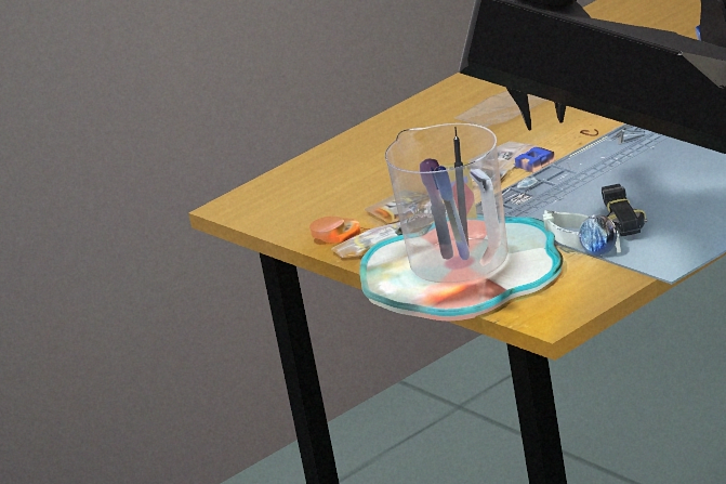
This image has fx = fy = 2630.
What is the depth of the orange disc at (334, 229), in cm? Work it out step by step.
Actual size ~ 5.7 cm
Edges: (310, 229), (360, 229)
Apparent size = 360 - 310 = 50 px
Distance from the camera = focal length * actual size / apparent size = 2630 * 5.7 / 50 = 299.8 cm
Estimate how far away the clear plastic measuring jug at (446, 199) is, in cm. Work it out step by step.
Actual size ~ 18.1 cm
Edges: (438, 124), (455, 282)
Apparent size = sqrt((455 - 438)**2 + (282 - 124)**2) = 159 px
Distance from the camera = focal length * actual size / apparent size = 2630 * 18.1 / 159 = 299.4 cm
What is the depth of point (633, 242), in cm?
288.7
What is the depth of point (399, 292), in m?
2.86
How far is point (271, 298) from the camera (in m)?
3.25
